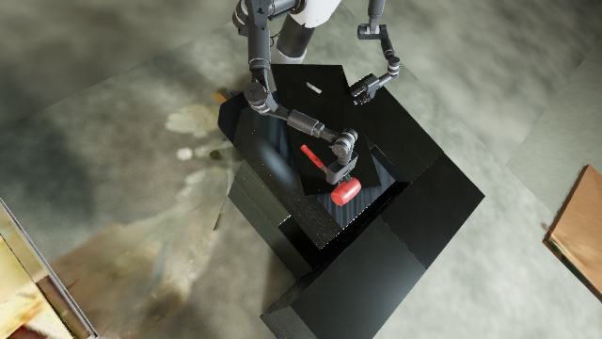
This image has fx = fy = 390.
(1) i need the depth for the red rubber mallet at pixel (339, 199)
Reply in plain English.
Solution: It's about 159 centimeters away.
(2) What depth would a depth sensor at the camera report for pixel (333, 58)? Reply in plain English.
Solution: Roughly 334 centimeters from the viewpoint.
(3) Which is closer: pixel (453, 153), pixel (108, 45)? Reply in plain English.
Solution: The closer one is pixel (108, 45).
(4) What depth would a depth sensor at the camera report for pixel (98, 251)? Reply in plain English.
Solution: Estimated at 215 centimeters.
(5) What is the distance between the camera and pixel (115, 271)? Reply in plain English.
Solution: 214 centimeters.
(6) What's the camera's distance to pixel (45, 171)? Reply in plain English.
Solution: 224 centimeters from the camera.
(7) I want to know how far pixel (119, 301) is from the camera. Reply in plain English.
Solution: Roughly 209 centimeters.
